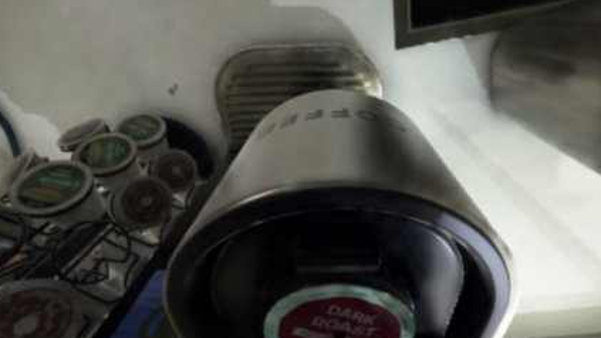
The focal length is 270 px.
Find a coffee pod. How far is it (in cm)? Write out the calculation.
Location: (360, 317)
Endpoints: (264, 328), (414, 328)
Size in pixels = 414 − 264 = 150 px
True size ≈ 4.9 cm
Distance = focal length × true size ÷ size in pixels = 270 × 4.9 ÷ 150 = 8.8 cm
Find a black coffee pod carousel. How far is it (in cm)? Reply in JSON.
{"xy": [77, 242], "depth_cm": 24.9}
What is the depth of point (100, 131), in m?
0.291
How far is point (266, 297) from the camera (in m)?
0.088
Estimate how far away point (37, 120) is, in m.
0.365
